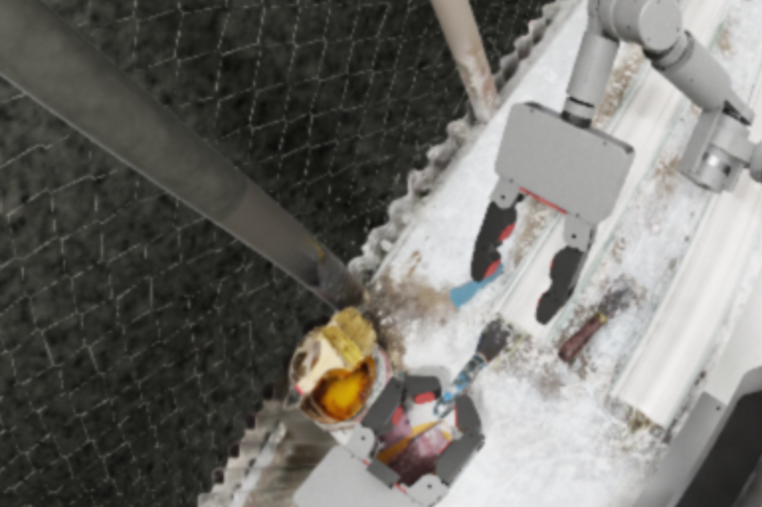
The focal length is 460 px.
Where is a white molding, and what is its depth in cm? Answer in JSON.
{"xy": [660, 377], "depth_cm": 68.9}
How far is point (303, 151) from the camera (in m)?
2.056
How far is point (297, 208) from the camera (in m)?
2.132
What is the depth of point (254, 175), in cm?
188.7
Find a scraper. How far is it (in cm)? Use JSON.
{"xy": [622, 294], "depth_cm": 77.2}
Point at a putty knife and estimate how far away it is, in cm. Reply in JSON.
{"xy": [499, 333], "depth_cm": 72.2}
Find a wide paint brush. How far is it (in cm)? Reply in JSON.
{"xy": [353, 339], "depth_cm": 79.6}
